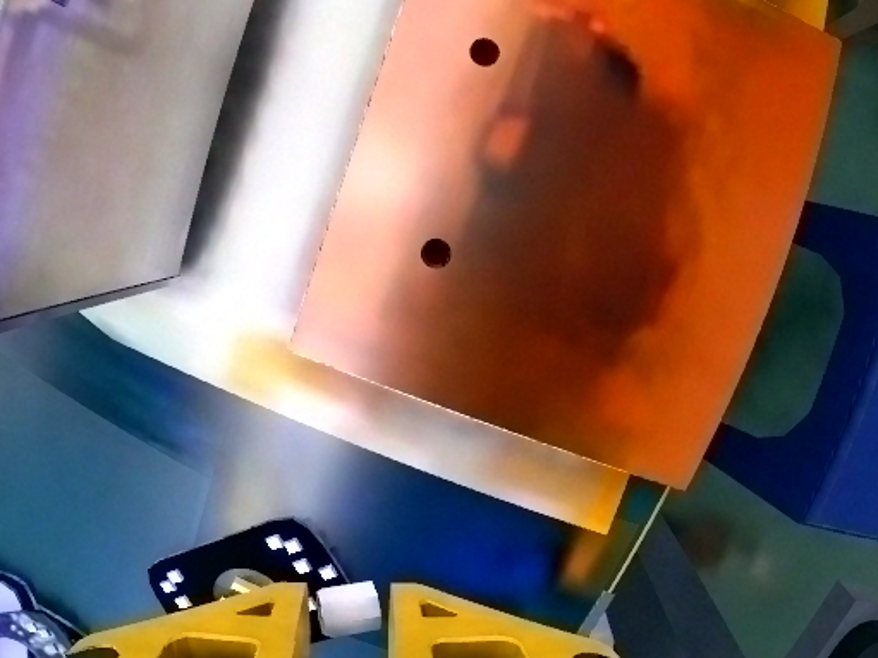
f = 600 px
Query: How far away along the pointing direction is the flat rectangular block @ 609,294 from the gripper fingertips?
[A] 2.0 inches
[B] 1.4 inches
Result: [A] 2.0 inches
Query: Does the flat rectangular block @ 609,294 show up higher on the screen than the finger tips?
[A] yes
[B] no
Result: [A] yes
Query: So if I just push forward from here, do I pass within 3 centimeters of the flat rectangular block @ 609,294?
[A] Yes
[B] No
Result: [B] No
